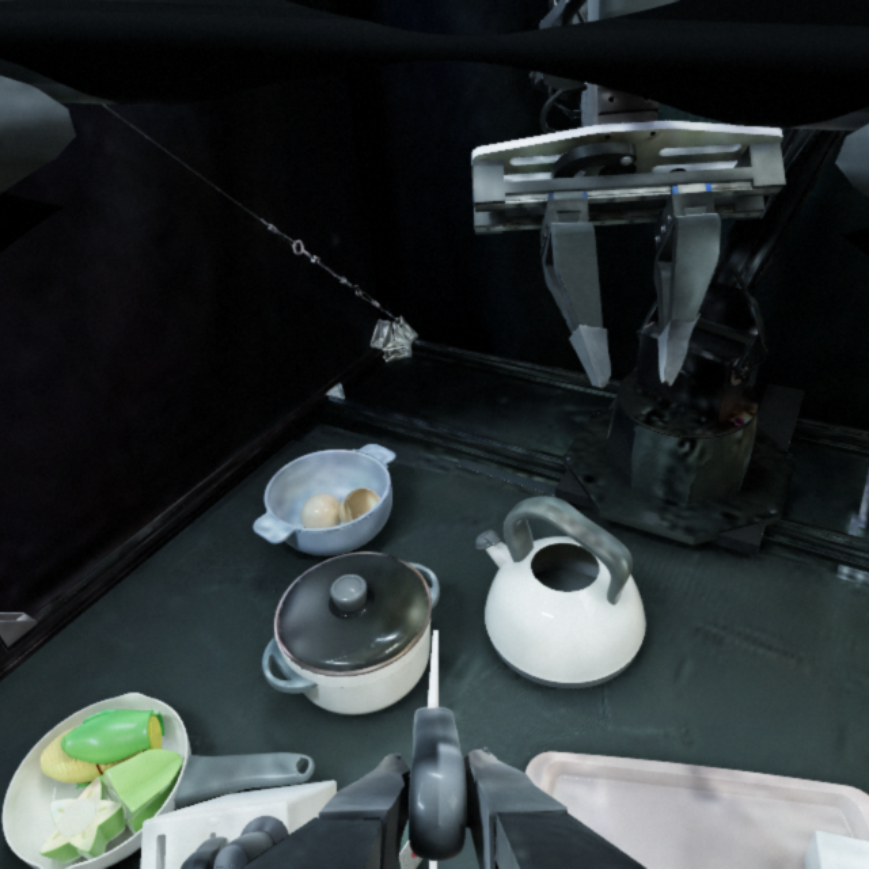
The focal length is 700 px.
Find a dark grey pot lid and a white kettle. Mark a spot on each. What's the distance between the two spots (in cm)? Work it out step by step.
Dark grey pot lid: at (361, 589), depth ≈ 50.9 cm
White kettle: at (543, 594), depth ≈ 51.8 cm
Difference in the image plane ≈ 13.4 cm
Depth difference = 51.8 - 50.9 = 0.9 cm
Straight-line distance = √(difference in the image plane² + depth difference²) = √(13.4² + 0.9²) = 13.4 cm
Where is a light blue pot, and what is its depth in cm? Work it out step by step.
Location: (365, 467)
Edge pixels: (264, 493), (392, 503)
Size in the image = √((392 - 264)² + (503 - 493)²) = 128 px
Physical size ≈ 12.1 cm
Distance from the camera = focal length · physical size / size in the image = 700 · 12.1 / 128 = 66.2 cm
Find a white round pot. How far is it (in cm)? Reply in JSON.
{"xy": [318, 687], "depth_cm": 49.5}
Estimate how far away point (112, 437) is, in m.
0.643
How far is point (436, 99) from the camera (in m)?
0.770
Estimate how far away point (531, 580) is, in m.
0.528
